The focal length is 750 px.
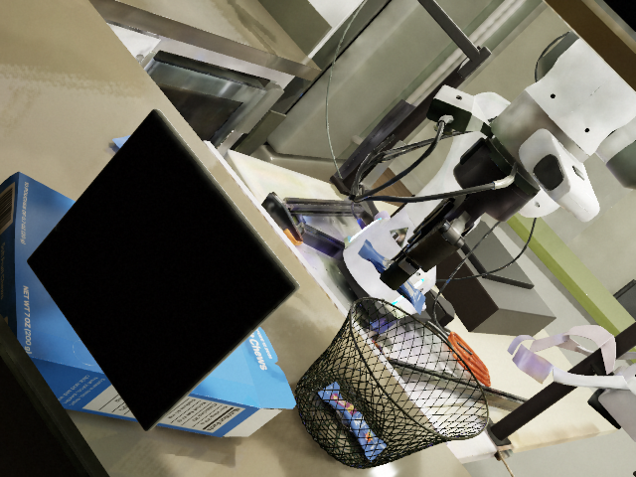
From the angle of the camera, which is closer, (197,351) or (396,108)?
(197,351)

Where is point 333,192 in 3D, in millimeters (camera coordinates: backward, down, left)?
(-1727, -106, -35)

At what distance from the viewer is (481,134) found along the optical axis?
49.04 inches

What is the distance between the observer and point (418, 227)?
2.646 ft

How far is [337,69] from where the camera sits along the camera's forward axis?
6.632ft

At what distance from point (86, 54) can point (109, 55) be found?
0.185ft

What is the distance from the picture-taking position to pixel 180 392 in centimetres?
35.8

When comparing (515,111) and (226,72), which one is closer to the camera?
(515,111)

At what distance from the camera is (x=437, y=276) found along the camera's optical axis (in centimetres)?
178.7

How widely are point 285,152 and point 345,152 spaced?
401mm

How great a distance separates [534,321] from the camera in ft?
6.401

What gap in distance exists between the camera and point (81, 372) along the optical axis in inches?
20.36

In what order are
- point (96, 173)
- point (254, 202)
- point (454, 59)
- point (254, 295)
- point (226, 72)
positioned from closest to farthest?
point (254, 295), point (96, 173), point (254, 202), point (226, 72), point (454, 59)

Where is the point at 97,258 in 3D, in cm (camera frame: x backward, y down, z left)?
(-37.4, 1.0, 10.9)

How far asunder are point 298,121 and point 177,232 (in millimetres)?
1755

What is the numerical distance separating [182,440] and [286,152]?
1583 mm

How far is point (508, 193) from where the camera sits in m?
0.708
